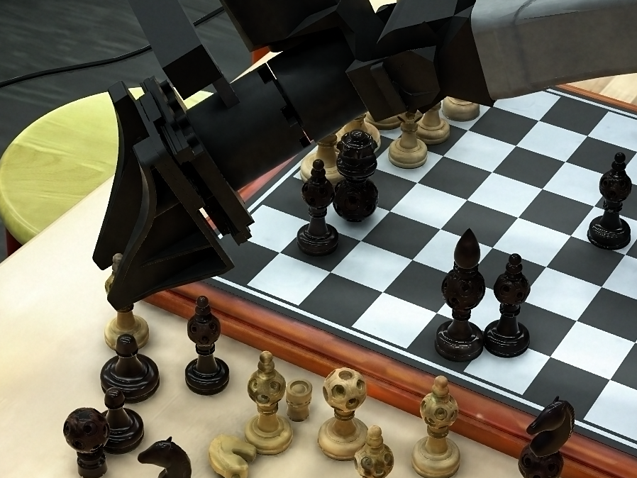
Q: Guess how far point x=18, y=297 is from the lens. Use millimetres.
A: Point x=18, y=297 lies at roughly 1007 millimeters from the camera.
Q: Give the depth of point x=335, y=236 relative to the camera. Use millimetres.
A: The distance between the lens and point x=335, y=236 is 1013 millimeters.
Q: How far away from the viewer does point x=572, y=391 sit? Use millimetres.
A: The camera sees point x=572, y=391 at a depth of 909 millimeters.
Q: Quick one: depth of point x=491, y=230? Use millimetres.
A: The z-distance from the camera to point x=491, y=230 is 1034 millimeters.
